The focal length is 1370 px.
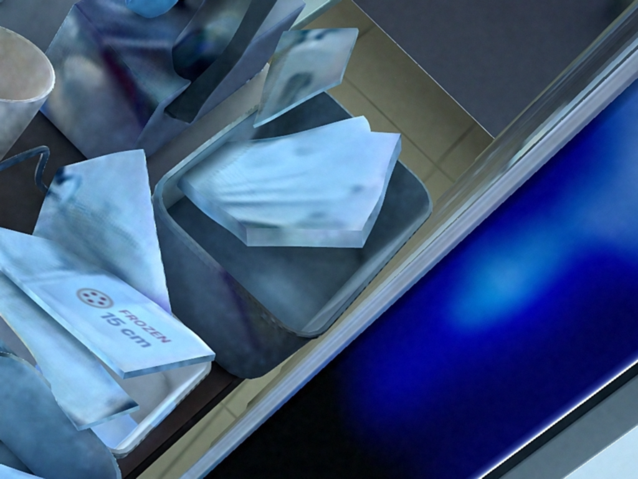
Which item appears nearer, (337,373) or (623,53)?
(337,373)

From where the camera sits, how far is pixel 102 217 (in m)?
0.883

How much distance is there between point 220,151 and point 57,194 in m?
0.165

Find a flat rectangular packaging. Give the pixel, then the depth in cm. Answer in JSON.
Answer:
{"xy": [52, 270], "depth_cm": 86.2}

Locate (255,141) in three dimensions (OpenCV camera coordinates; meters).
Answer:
(-0.049, -0.075, 1.043)

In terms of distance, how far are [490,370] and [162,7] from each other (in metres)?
0.661

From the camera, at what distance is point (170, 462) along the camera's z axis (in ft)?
6.171

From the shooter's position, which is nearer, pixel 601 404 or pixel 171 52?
pixel 601 404

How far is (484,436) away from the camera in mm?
421

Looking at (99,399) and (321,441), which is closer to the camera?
(321,441)

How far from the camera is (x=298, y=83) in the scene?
104.9 cm

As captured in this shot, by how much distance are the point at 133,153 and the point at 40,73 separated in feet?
0.326

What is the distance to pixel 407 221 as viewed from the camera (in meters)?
1.114

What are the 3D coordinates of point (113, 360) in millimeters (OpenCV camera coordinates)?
(-120, 70, 796)

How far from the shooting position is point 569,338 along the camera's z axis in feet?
1.290

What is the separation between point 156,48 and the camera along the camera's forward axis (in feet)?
3.327

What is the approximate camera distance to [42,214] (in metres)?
0.897

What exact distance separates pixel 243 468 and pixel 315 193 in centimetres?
51.5
